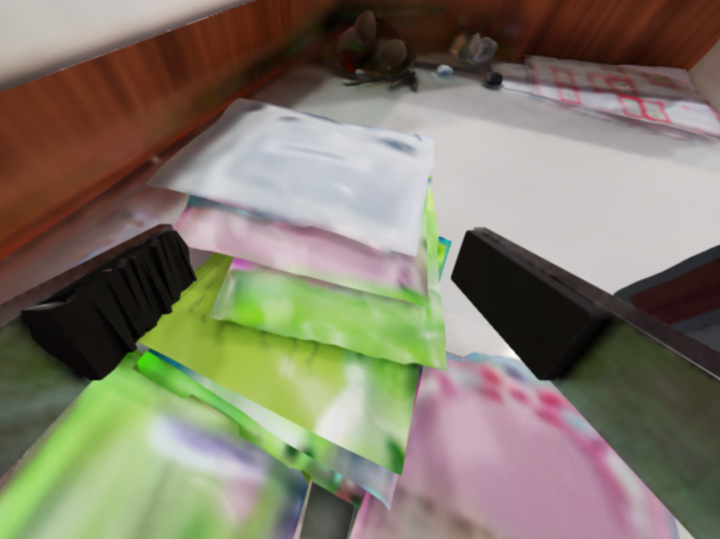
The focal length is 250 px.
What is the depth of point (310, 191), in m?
0.09
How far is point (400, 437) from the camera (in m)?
0.08
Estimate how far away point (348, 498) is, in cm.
9.3
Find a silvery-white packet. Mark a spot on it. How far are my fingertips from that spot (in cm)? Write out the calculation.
Where the fingertips would meet: at (324, 253), depth ≈ 8.7 cm
Silvery-white packet: at (322, 165), depth ≈ 9.8 cm
Ahead = object depth − fingertip depth = 9.8 − 8.7 = 1.1 cm
Right of the fingertips ≈ -0.1 cm
Down from the fingertips ≈ -3.8 cm
Total distance = √(ahead² + right² + down²) = √(1.1² + (-0.1)² + (-3.8)²) = 4.0 cm
